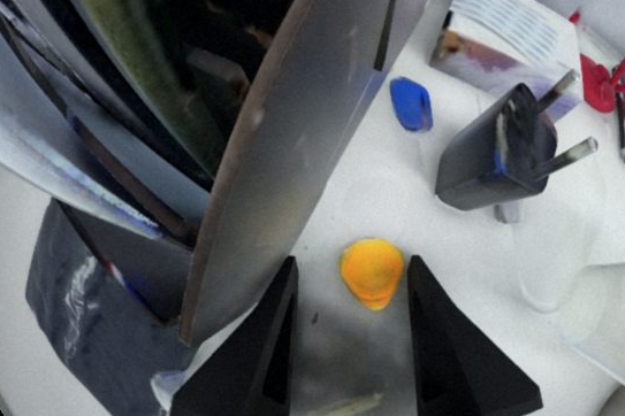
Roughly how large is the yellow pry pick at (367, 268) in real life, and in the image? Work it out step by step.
Actual size ≈ 3.0 cm
Edges: (340, 255), (399, 284)
Size in the image = √((399 − 340)² + (284 − 255)²) = 66 px
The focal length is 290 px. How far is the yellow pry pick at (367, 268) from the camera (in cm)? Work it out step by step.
Distance from the camera = focal length × actual size ÷ size in the image = 290 × 3.0 ÷ 66 = 13.2 cm
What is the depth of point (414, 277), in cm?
10.8
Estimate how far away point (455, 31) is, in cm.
12.1
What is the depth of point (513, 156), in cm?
7.8
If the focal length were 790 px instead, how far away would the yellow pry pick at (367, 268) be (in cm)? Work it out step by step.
Distance from the camera = focal length × actual size ÷ size in the image = 790 × 3.0 ÷ 66 = 35.9 cm
